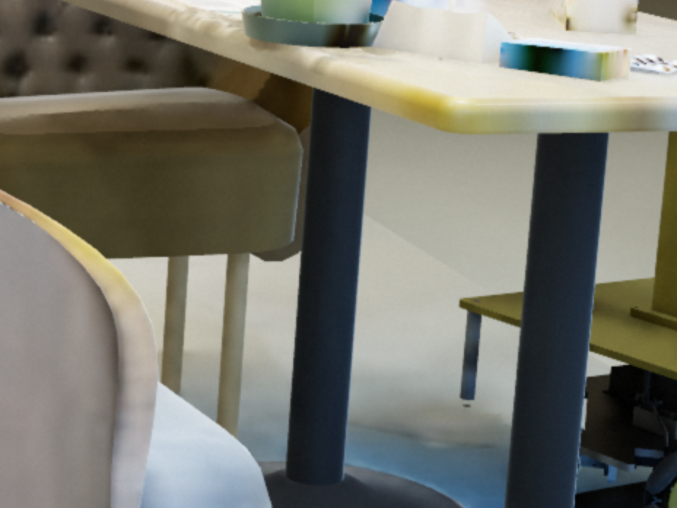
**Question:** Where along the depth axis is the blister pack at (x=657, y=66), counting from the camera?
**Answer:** Looking through the camera, the blister pack at (x=657, y=66) is about 2.71 metres away.

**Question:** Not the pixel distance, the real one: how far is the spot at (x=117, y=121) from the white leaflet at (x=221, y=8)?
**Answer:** Straight-line distance, the spot at (x=117, y=121) to the white leaflet at (x=221, y=8): 0.65 metres.

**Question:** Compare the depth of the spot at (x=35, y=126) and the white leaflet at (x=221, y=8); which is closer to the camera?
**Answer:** In the depth comparison of the spot at (x=35, y=126) and the white leaflet at (x=221, y=8), the closer one is the white leaflet at (x=221, y=8).

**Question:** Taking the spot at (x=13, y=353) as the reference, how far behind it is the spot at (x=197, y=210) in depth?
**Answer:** Relative to the spot at (x=13, y=353), the spot at (x=197, y=210) is further back by 1.74 metres.

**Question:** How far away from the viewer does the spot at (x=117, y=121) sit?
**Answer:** From where the picture was taken, the spot at (x=117, y=121) is about 3.61 metres away.

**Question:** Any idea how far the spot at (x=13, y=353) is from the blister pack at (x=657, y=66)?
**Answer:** Measured point to point, the spot at (x=13, y=353) and the blister pack at (x=657, y=66) are 1.07 metres apart.

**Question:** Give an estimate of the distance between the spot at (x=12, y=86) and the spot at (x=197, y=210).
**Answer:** As the crow flies, the spot at (x=12, y=86) to the spot at (x=197, y=210) is 0.44 metres.

